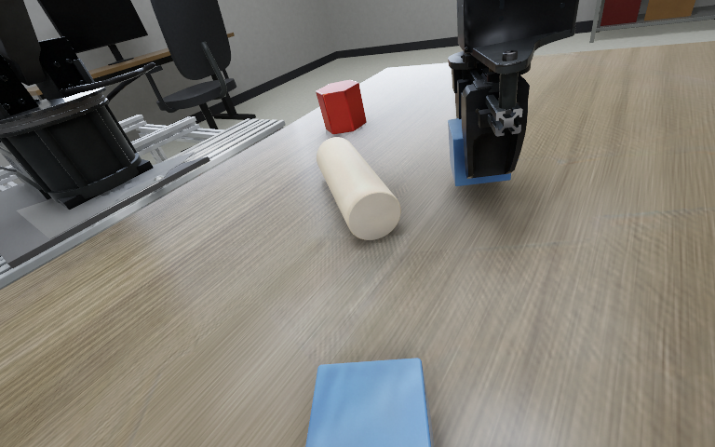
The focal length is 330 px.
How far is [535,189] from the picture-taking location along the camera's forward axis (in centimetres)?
19.5

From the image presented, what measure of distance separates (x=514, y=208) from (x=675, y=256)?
69 millimetres

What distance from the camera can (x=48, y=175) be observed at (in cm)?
31.2

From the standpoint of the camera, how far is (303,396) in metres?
0.12

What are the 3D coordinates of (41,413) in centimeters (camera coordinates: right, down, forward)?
(-13.5, 8.1, 14.1)

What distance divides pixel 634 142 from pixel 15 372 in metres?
0.37

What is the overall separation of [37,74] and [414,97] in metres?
0.36

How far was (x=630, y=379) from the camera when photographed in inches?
4.14

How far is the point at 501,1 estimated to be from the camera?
13.9cm

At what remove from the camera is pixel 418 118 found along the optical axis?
1.071 ft

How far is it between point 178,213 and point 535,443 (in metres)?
0.27

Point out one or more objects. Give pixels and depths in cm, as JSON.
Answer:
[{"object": "red hexagonal block", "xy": [339, 95], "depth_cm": 31.3}]

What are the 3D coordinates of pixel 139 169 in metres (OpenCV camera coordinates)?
(-0.235, -0.058, 0.357)

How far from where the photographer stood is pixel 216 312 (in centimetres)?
16.8

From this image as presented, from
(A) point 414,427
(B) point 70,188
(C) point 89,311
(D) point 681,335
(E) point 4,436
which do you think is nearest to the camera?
(A) point 414,427

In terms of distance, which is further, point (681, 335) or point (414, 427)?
point (681, 335)

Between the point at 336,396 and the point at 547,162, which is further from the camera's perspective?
the point at 547,162

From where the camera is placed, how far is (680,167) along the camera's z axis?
184 millimetres
